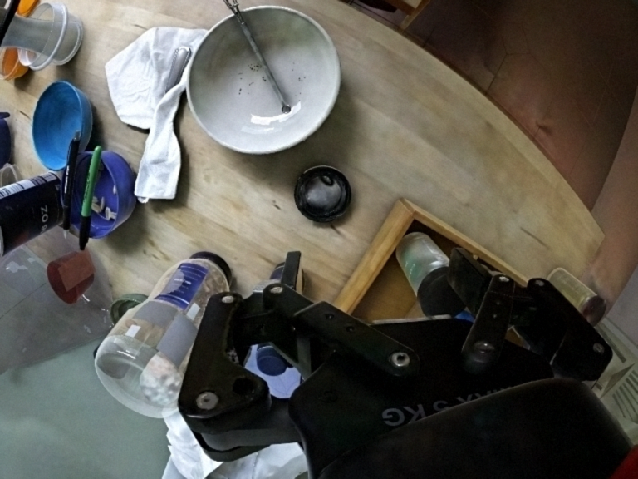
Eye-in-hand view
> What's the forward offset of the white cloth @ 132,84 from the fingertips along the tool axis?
Approximately 160mm.
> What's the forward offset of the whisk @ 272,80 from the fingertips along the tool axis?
Approximately 130mm.
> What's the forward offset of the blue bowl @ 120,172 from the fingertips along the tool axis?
Approximately 129mm.
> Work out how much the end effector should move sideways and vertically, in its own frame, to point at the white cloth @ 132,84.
Left: 254mm, up: 147mm.
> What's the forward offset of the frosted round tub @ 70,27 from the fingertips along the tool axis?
Approximately 130mm.
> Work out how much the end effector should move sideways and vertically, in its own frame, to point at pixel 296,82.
Left: 54mm, up: 121mm.
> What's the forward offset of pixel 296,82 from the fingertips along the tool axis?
Approximately 148mm.
